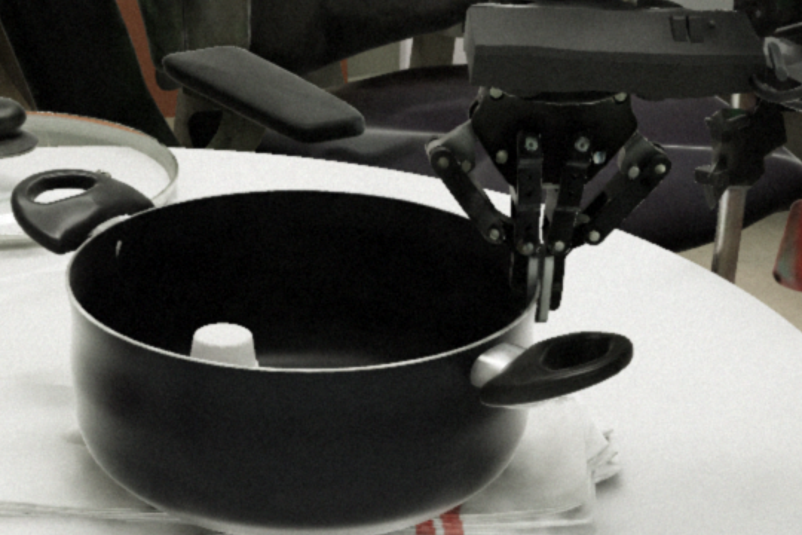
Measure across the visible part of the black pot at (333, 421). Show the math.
Physical size: about 26.4 cm
Edges: (69, 345), (589, 387)
Size in the image = sqrt((589 - 69)^2 + (387 - 345)^2) = 522 px
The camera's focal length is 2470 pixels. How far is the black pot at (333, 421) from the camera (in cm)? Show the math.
Distance = focal length * physical size / size in the image = 2470 * 26.4 / 522 = 124.9 cm
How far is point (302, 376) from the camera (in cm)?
116.3
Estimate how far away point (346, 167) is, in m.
1.729
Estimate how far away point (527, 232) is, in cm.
125.3
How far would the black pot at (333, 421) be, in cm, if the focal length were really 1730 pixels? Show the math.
Distance = focal length * physical size / size in the image = 1730 * 26.4 / 522 = 87.5 cm
